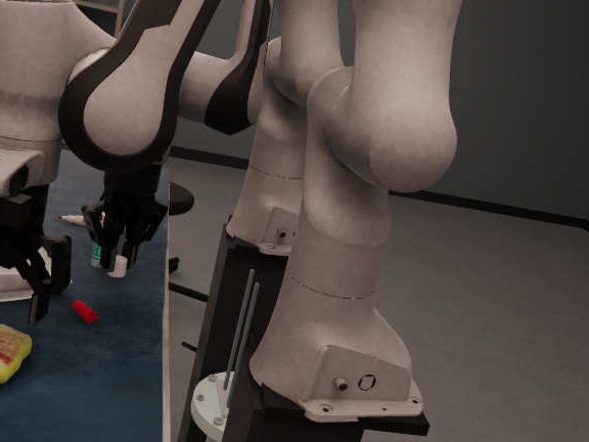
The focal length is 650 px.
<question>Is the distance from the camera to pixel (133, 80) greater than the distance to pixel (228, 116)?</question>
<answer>nope</answer>
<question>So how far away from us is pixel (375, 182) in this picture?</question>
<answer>65.9 cm</answer>
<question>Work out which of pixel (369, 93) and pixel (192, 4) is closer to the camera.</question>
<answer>pixel (192, 4)</answer>
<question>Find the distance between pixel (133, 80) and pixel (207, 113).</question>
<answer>35.7 cm</answer>
